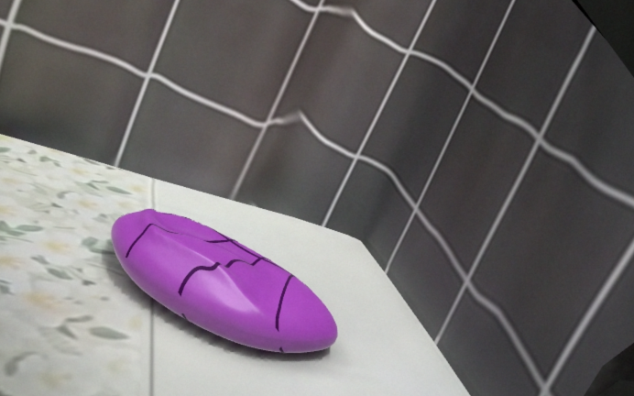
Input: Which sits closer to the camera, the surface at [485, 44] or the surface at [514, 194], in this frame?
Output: The surface at [514, 194]
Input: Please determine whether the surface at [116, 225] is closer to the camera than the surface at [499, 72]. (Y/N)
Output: Y
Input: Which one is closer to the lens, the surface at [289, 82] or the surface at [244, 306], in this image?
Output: The surface at [244, 306]
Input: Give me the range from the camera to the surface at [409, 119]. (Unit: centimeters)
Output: About 65 cm
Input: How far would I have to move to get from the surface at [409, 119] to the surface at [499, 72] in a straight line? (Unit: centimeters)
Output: About 13 cm
